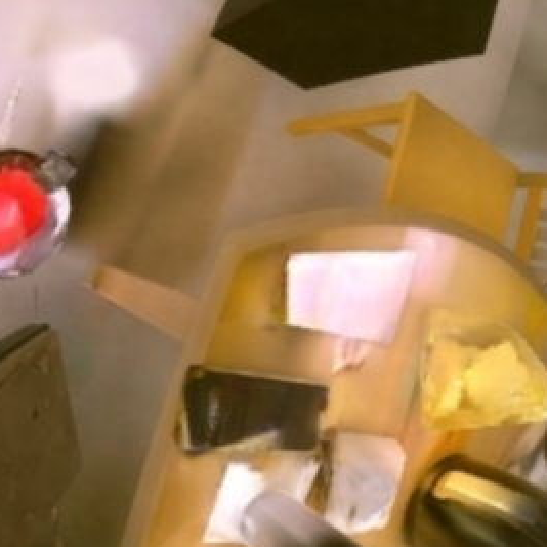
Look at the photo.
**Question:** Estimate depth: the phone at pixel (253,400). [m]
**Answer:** 0.461 m

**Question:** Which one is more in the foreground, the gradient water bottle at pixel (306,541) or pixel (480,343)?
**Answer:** The gradient water bottle at pixel (306,541)

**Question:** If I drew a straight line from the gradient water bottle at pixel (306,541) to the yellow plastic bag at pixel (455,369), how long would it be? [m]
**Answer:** 0.217 m

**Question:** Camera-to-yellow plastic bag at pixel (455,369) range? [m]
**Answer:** 0.486 m

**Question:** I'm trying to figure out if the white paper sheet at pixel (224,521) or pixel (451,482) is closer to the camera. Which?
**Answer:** The white paper sheet at pixel (224,521)

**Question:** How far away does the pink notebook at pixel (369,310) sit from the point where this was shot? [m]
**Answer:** 0.532 m

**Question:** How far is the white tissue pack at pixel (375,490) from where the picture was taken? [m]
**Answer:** 0.484 m

